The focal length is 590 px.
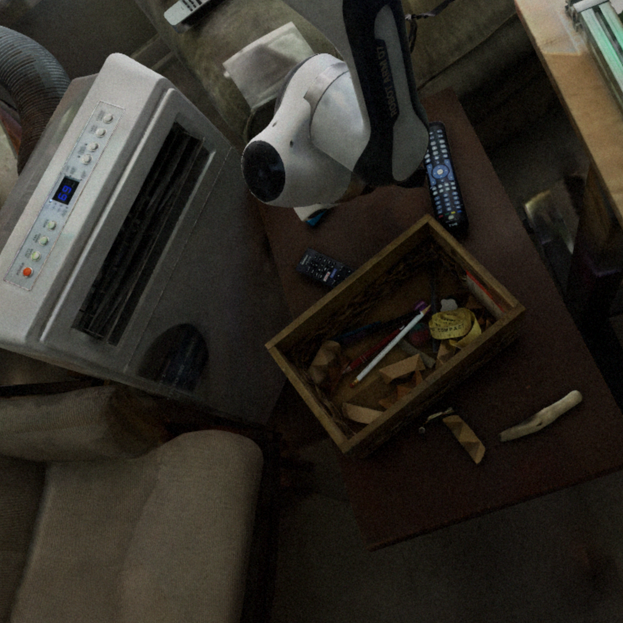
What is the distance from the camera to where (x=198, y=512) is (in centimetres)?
102.2

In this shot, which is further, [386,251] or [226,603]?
[226,603]

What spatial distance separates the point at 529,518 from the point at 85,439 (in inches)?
36.92

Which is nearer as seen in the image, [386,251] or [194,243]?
[386,251]

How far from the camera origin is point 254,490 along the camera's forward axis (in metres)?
1.042

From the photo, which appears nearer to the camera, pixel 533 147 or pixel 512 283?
pixel 512 283

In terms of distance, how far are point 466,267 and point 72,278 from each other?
1.855 ft

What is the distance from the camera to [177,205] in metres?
1.003

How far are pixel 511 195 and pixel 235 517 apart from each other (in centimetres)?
105.8

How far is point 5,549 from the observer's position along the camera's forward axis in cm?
112.5

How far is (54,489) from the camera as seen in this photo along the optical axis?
1201 millimetres

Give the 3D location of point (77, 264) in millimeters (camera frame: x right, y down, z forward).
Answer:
(-345, -69, 877)

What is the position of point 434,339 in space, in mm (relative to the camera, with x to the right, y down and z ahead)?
(183, 42, 880)

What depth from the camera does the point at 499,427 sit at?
0.835m

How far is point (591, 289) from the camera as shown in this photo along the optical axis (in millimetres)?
1058

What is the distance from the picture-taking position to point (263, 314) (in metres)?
1.294

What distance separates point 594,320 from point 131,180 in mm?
947
